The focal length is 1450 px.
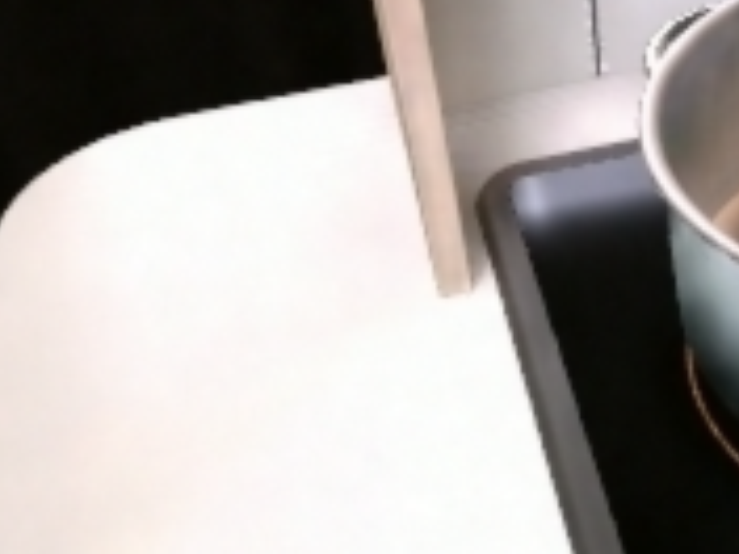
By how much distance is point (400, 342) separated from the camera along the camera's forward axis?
30.6 centimetres

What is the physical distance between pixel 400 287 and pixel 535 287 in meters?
0.03

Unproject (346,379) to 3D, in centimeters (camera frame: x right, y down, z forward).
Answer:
(-0.4, 2.1, 30.0)

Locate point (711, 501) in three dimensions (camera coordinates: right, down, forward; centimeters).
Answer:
(6.0, 4.0, 25.1)

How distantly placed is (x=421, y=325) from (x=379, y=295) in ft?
0.05

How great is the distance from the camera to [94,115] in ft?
3.90

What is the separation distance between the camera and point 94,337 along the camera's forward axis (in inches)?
12.86

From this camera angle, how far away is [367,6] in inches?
47.15

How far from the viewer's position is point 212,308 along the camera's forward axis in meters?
0.33

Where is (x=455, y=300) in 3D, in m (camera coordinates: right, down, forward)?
(0.019, 0.005, 0.314)

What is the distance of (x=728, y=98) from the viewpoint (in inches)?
11.29

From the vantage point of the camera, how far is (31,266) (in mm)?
352

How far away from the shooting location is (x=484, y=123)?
36.6cm

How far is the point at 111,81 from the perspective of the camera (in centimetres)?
119.5
